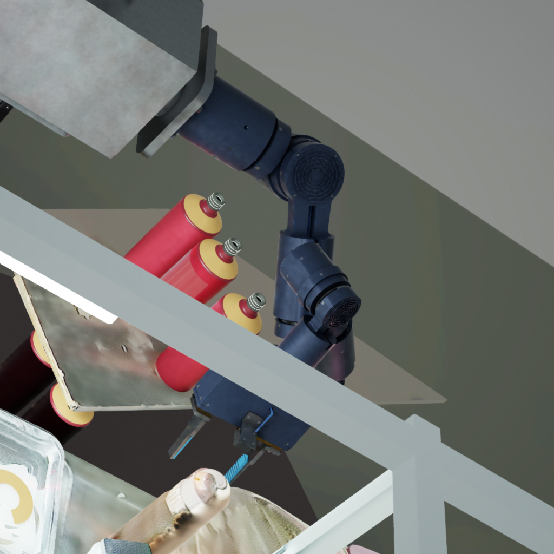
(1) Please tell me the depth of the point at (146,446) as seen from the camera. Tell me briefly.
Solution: It's roughly 2.91 metres from the lens.
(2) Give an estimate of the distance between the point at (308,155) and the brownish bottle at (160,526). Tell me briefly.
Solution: That's roughly 0.57 metres.
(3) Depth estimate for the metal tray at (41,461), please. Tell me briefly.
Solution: Approximately 2.50 metres.
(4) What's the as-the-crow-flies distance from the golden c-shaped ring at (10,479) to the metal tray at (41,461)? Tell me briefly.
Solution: About 0.08 metres.
